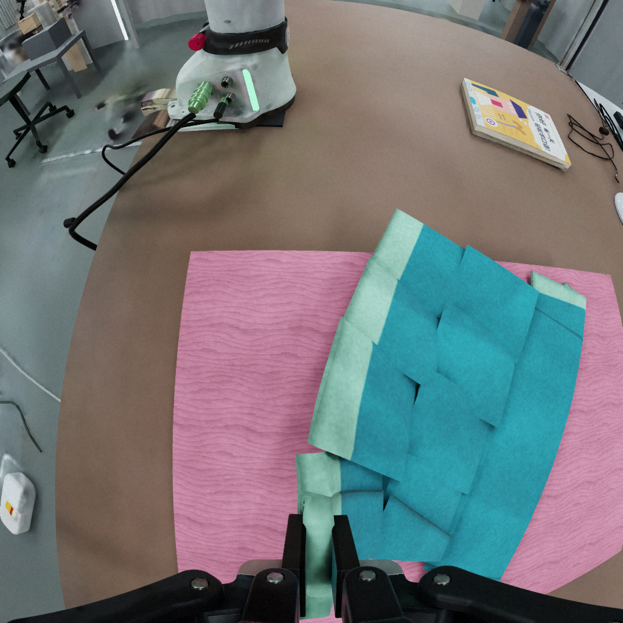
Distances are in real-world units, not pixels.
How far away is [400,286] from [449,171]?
31.8 centimetres

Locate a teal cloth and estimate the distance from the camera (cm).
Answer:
(460, 366), 22.3 cm

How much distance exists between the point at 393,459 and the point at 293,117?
0.500 meters

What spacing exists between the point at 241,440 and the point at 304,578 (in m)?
0.167

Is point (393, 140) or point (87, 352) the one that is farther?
point (393, 140)

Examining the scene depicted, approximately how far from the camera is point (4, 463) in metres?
0.855

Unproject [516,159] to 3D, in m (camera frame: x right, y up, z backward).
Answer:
(0.375, 0.278, -0.459)

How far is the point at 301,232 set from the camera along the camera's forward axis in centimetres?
39.0

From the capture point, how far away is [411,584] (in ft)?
0.203

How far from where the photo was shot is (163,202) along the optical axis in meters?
0.398

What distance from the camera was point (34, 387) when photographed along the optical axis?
3.204 feet

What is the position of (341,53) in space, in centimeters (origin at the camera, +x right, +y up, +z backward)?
(6.4, 56.1, -53.7)

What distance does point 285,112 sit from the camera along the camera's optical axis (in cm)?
45.5

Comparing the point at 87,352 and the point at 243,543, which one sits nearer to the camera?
the point at 243,543

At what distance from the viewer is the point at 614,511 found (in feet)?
0.647

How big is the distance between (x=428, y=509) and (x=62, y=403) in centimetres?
42.0

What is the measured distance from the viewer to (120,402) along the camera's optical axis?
12.53 inches

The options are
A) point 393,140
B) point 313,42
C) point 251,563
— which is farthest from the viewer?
point 313,42
